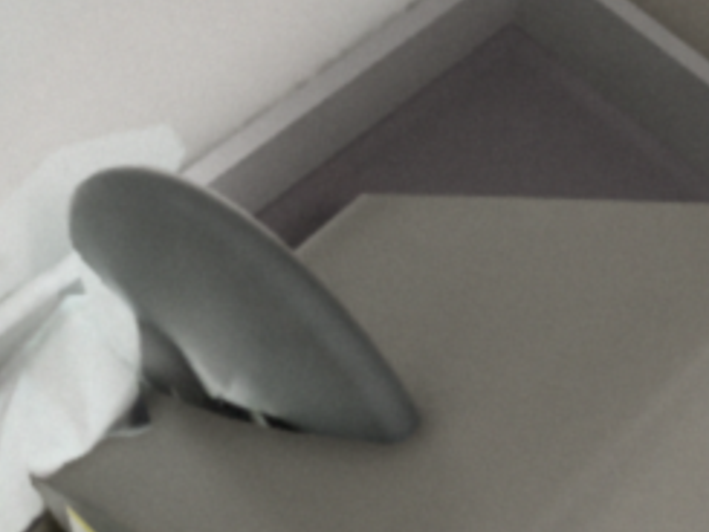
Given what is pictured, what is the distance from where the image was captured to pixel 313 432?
2.216 ft

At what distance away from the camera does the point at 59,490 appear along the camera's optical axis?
77.3 cm

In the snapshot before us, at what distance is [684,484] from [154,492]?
29.0cm

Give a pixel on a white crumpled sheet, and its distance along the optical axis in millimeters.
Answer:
(68, 417), 826 millimeters

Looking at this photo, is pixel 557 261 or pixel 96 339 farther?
pixel 96 339

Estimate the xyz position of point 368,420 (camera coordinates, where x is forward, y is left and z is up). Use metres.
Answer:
(0.632, -0.007, -0.072)

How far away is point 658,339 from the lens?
1.972 ft

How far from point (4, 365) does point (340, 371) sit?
348 mm

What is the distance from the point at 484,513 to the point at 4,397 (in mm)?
428

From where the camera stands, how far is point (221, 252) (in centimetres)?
63.5

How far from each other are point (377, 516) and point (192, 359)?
18.0cm

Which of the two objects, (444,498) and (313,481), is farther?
(313,481)

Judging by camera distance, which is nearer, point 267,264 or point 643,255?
point 267,264

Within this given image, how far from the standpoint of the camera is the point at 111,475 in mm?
752

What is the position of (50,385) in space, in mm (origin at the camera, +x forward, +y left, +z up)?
(849, 190, -75)

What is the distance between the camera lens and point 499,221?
789mm

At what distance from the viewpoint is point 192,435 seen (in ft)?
2.44

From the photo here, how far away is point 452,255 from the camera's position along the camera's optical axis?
779 millimetres
